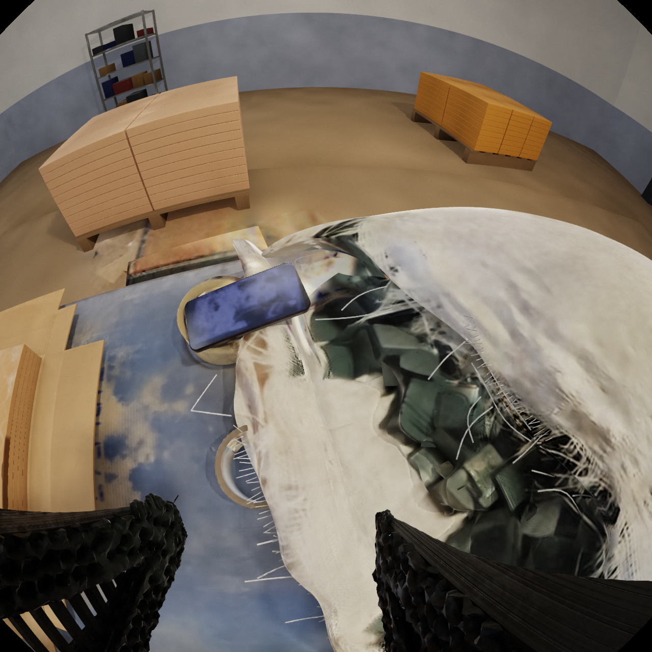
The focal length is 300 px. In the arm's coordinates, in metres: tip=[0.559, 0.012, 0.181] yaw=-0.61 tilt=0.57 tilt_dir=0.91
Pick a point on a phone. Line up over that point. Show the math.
Phone: at (221, 311)
Where the gripper would land: (303, 511)
Gap right in the image ≈ -0.103 m
Gap up in the image ≈ 0.211 m
Image right, in the arm's axes = (cos(yaw), sin(yaw)) = (cos(-0.61), sin(-0.61)) = (0.820, -0.573)
Image up, in the arm's axes = (-sin(yaw), cos(yaw)) = (0.573, 0.820)
Move = gap right × image right + gap up × image up = -0.103 × (0.820, -0.573) + 0.211 × (0.573, 0.820) = (0.036, 0.232) m
New position = tip + move = (0.559, 0.012) + (0.036, 0.232) = (0.595, 0.244) m
Length of the move = √(0.036² + 0.232²) = 0.235 m
Lined up before the move (within 0.02 m)? 0.235 ≥ 0.02, so no
